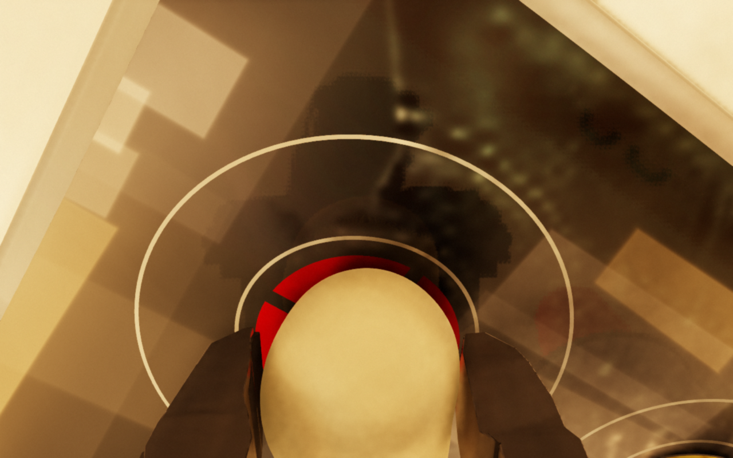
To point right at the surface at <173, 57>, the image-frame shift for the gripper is up.
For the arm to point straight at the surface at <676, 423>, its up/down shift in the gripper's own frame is 0.028 metres down.
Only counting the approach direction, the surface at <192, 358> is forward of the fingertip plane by 0.009 metres.
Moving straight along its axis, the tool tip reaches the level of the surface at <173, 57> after 0.010 metres.
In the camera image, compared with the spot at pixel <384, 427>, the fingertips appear higher.
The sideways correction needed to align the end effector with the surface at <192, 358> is 0.042 metres to the left.
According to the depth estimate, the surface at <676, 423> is 0.168 metres from the camera.
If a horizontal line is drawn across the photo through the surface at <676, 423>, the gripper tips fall above it.
